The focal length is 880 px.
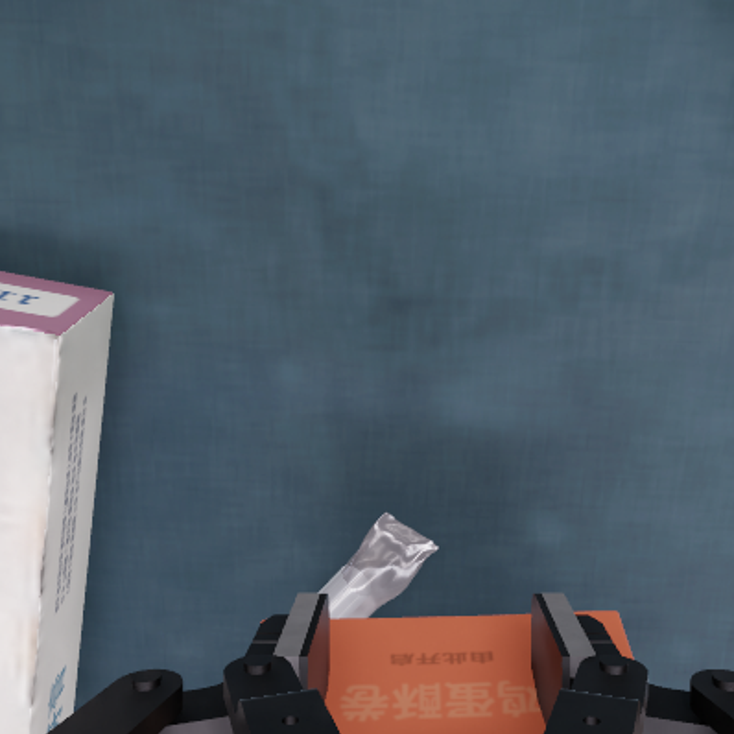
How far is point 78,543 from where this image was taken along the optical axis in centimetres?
27.5

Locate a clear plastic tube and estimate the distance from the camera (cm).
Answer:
[378, 574], 27.6 cm

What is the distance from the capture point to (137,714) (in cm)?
14.6

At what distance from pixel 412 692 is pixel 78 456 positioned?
4.60 inches

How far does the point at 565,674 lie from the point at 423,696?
44mm

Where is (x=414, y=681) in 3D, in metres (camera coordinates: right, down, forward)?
(0.011, 0.071, 0.204)

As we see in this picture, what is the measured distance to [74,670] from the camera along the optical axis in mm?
302

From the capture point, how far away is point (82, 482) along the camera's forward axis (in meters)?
0.265

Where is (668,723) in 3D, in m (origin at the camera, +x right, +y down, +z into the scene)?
(0.051, 0.060, 0.150)

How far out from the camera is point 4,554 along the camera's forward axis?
245 millimetres

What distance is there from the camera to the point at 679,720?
0.150 metres

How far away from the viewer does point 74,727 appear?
0.466ft

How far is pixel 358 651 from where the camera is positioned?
0.214 metres
